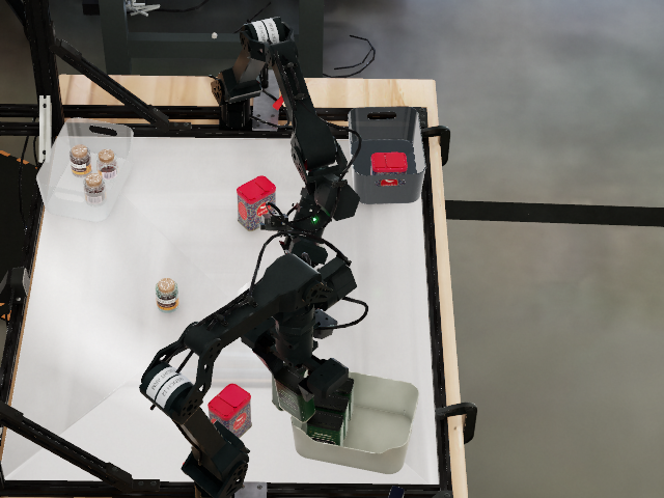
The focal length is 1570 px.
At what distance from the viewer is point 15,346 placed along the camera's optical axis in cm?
271.4

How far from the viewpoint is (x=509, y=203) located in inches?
165.01

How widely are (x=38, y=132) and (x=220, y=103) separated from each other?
1.220ft

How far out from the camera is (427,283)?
2831 mm

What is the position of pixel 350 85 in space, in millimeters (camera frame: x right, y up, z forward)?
(37, 336, 3235)

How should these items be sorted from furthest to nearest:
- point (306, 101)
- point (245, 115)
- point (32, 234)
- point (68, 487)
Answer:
point (245, 115) > point (32, 234) > point (306, 101) > point (68, 487)

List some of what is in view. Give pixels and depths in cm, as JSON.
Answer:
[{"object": "light grey plastic bin", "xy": [385, 409], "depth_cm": 264.3}, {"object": "small spice jar", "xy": [85, 167], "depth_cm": 300.5}, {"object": "spice tin", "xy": [288, 391], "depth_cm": 246.2}]

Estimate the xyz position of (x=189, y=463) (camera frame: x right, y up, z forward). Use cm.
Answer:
(-22.2, -33.3, 244.4)

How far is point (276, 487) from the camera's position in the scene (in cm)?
252.6

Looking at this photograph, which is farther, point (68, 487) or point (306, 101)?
point (306, 101)

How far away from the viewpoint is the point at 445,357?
273.9cm

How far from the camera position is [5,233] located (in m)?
4.07

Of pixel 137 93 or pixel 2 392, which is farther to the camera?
pixel 137 93

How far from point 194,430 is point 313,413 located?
0.29 m

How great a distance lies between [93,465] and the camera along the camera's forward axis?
8.081 feet

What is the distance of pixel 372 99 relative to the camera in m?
3.21

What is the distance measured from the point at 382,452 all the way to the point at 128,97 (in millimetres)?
941

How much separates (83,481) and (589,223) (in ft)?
6.55
